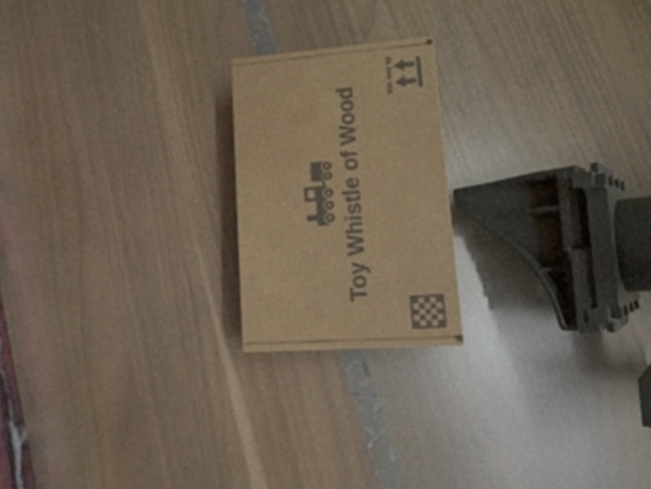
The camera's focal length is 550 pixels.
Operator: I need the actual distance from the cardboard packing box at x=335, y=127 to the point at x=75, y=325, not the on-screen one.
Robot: ~10.5 inches.
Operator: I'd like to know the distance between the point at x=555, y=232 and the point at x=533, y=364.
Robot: ~4.3 inches.
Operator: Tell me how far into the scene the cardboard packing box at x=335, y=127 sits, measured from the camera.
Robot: ~15.1 inches.
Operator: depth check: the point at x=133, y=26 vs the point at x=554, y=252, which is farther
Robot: The point at x=133, y=26.
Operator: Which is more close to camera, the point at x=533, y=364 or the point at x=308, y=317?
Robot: The point at x=308, y=317.
